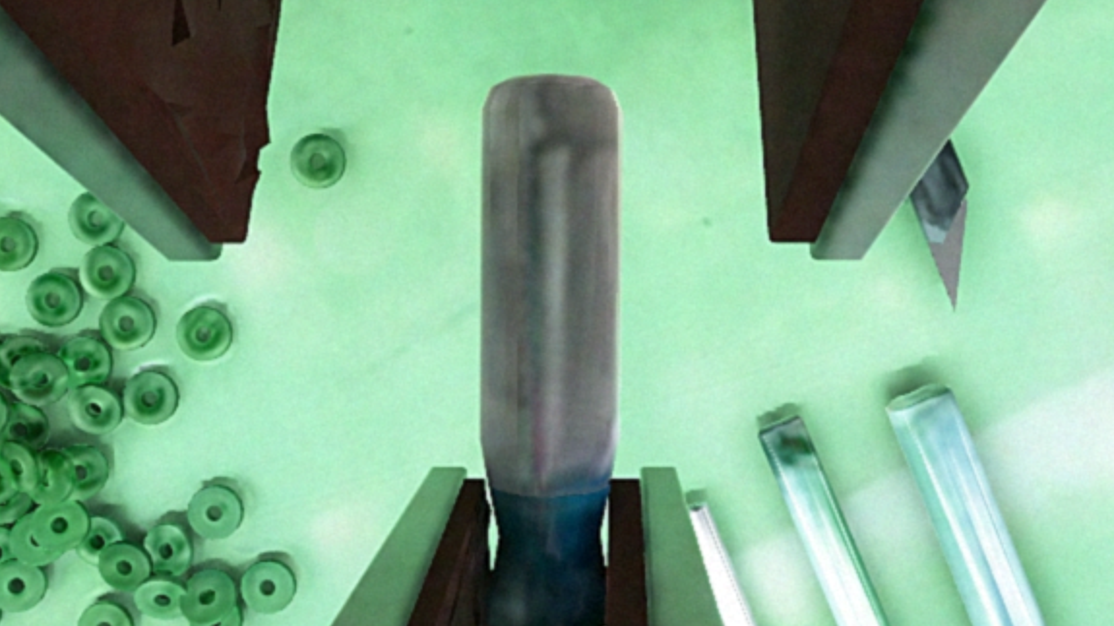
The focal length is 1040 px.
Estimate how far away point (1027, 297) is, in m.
0.20
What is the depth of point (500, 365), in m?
0.09
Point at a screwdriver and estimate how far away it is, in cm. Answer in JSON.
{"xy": [547, 431], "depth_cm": 9.0}
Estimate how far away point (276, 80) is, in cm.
19.4
